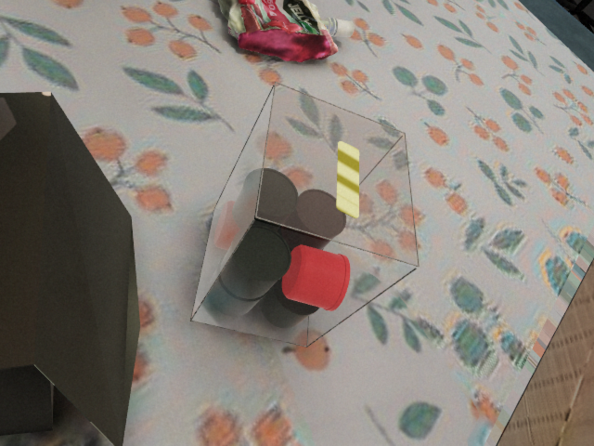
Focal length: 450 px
excess range of pixel <482, 253> relative to the clear plastic box at pixel <361, 172>	183 millimeters
pixel <230, 440> or pixel <381, 371> nearer camera	Pixel <230, 440>
distance camera to pixel <391, 435>	266 millimeters
depth order pixel <21, 416> vs pixel <584, 45> - farther	Pixel <584, 45>
pixel <420, 190> distance to camera	397 millimeters
3D distance between the clear plastic box at pixel <361, 172> and pixel <21, 416>	174 millimeters
point-to-point distance pixel <420, 190>–pixel <381, 371>	174 millimeters
